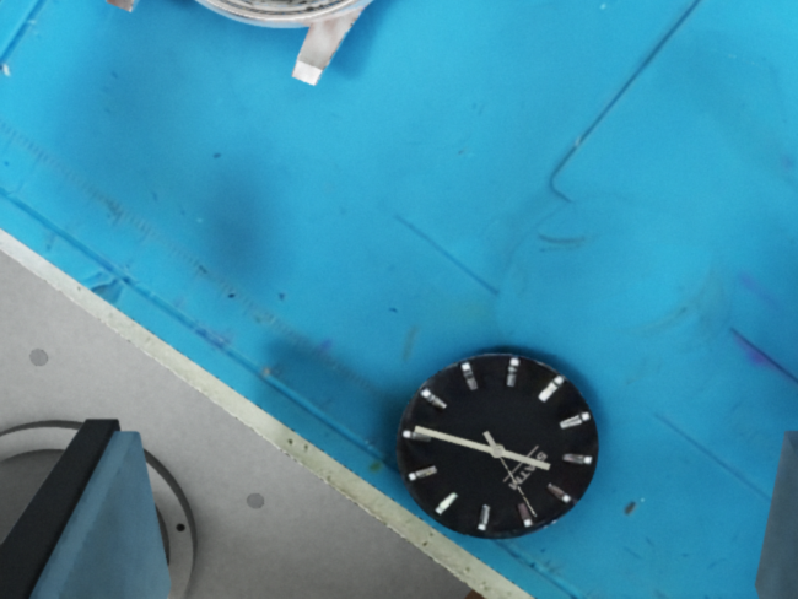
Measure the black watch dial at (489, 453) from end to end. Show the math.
Physical span ≈ 3.4 cm
Endpoints: (428, 515), (565, 378)
Span in pixels = sqrt((565 - 428)^2 + (515 - 378)^2) = 194 px
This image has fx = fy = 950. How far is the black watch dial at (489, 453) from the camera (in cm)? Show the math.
Depth = focal length * physical span / span in pixels = 950 * 3.4 / 194 = 16.6 cm
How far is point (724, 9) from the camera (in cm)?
14.5
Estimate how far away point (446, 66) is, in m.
0.15
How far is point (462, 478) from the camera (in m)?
0.16
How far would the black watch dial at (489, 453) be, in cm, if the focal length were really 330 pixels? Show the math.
Depth = focal length * physical span / span in pixels = 330 * 3.4 / 194 = 5.8 cm
